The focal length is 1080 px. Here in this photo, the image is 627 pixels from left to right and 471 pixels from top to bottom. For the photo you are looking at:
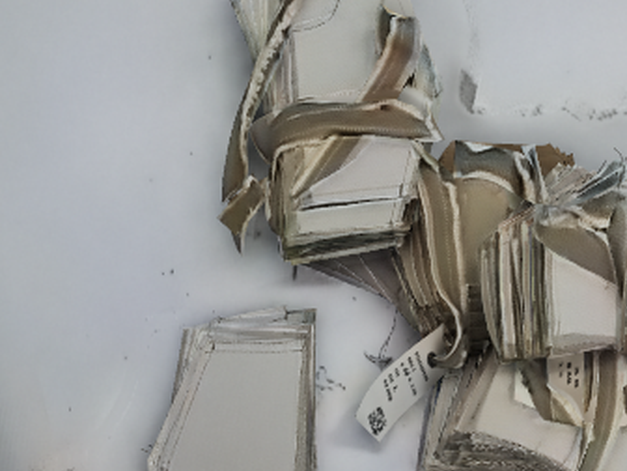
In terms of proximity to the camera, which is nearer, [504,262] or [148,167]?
[504,262]

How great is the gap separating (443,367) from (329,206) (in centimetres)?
12.8

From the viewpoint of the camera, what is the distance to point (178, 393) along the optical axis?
0.689 meters

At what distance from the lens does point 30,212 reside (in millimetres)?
712

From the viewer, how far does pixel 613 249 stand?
643 millimetres

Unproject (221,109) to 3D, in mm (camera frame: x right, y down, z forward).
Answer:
(-62, -84, 730)

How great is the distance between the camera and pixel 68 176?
0.717 metres

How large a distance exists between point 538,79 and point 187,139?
243 mm

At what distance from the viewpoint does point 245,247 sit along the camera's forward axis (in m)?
0.718

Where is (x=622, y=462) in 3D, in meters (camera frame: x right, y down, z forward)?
(0.194, 0.142, 0.666)

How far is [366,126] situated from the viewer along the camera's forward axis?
2.208 feet

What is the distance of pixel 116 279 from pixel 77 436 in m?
0.105

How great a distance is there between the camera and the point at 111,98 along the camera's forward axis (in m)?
0.726

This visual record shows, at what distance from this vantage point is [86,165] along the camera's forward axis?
71.9 cm

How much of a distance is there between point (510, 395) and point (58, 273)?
0.991 ft

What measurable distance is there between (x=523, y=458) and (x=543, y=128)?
0.226 m

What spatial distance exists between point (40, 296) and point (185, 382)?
0.366 feet

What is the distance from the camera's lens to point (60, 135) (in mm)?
720

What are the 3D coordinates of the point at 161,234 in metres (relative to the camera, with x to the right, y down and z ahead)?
(-0.100, 0.000, 0.716)
